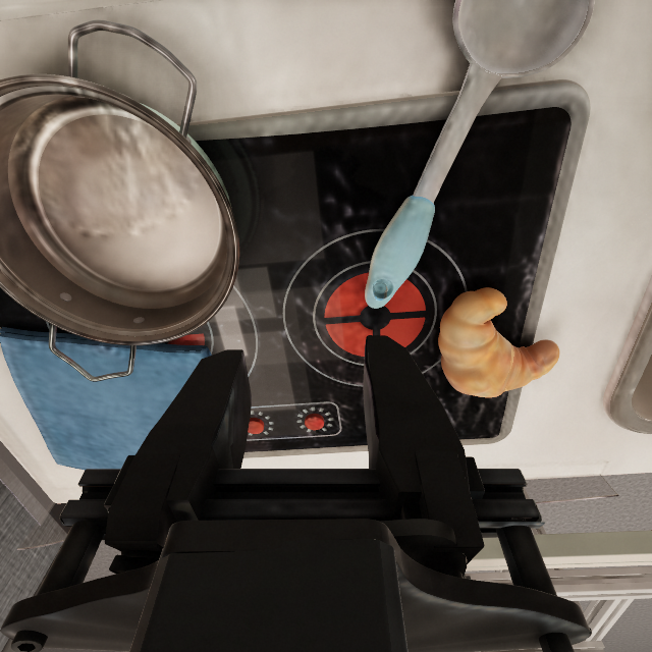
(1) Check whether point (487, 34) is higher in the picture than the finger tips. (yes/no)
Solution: yes
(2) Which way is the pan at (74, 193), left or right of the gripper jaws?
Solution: left
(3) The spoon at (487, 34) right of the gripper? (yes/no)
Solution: yes
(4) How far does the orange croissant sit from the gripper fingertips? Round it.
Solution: 9 centimeters
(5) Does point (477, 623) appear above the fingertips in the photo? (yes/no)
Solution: no
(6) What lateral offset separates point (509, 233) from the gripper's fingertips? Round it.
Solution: 9 centimeters to the right
